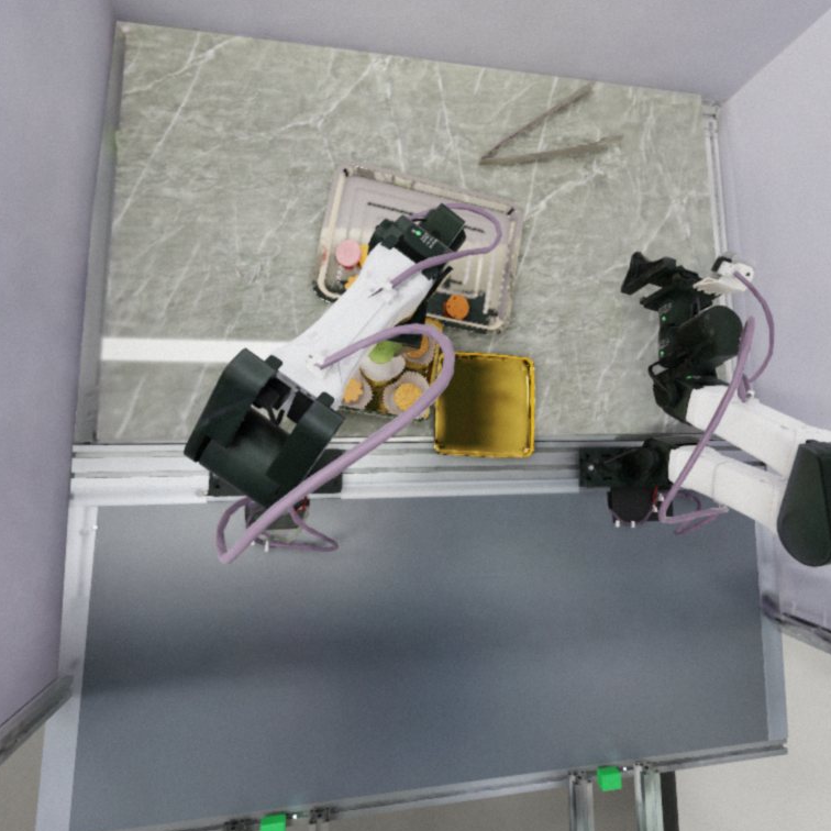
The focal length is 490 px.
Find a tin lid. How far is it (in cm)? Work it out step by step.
Position in the image: (487, 417)
Opposite edges: (483, 457), (486, 352)
Size in the image = sqrt((486 - 483)^2 + (457 - 352)^2) = 105 px
True size ≈ 18.2 cm
Distance from the camera = focal length * true size / size in the image = 490 * 18.2 / 105 = 84.9 cm
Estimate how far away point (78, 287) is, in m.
0.745
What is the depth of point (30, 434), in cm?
62.4
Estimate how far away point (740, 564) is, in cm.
90.8
